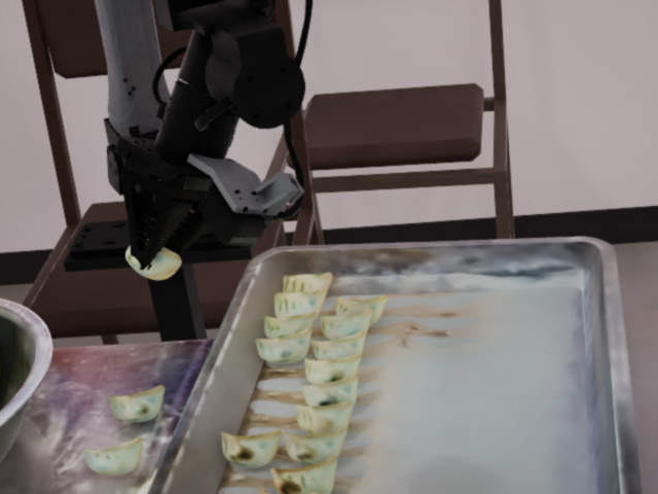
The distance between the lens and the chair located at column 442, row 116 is 201.4 centimetres.
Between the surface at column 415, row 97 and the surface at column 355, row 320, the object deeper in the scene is the surface at column 415, row 97.
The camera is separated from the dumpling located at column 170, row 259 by 94.3 centimetres.
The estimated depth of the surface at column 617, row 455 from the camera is 83.0 centimetres.
